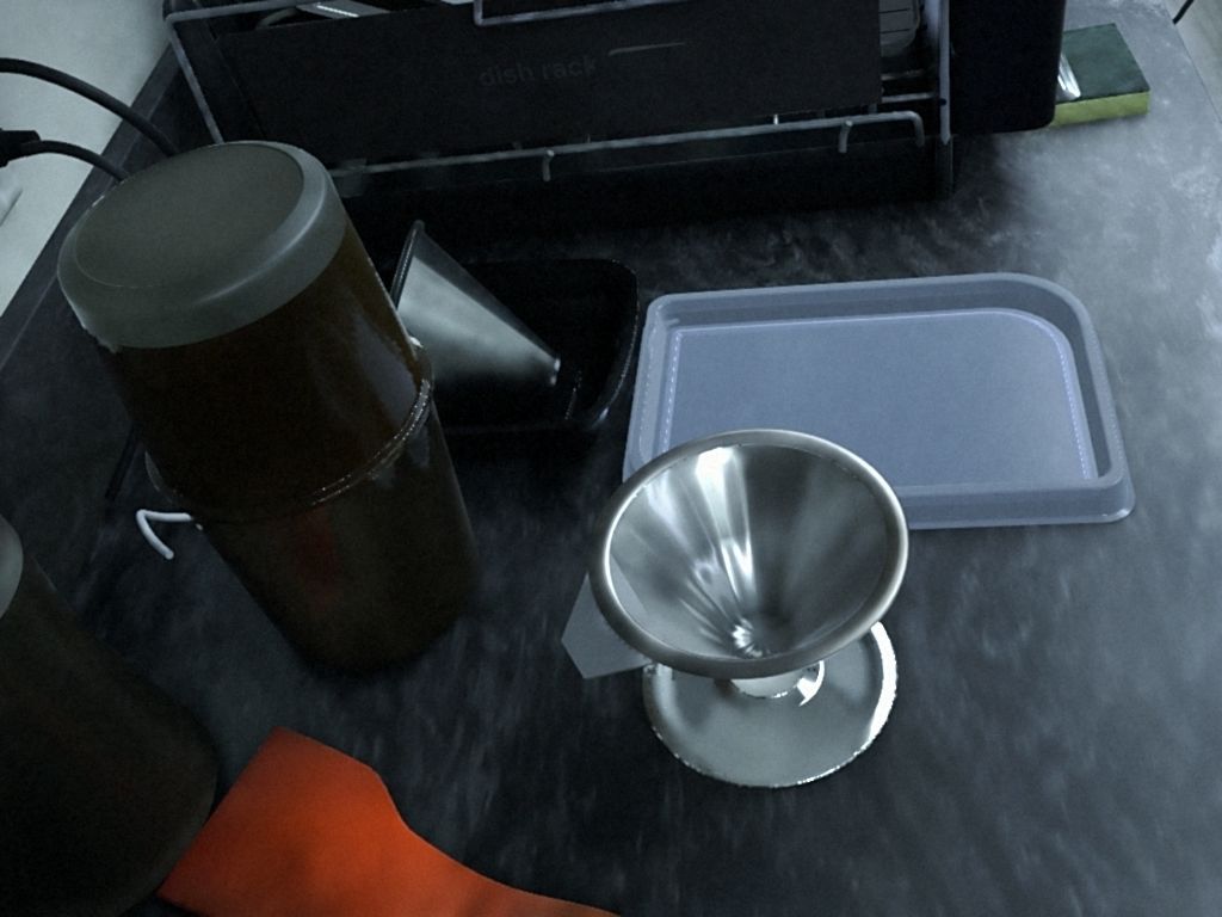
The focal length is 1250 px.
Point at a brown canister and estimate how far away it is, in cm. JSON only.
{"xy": [205, 317], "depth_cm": 40.0}
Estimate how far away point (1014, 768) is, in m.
0.457
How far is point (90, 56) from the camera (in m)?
0.687
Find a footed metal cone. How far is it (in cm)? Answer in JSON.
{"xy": [800, 547], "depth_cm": 47.7}
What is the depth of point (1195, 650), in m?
0.476
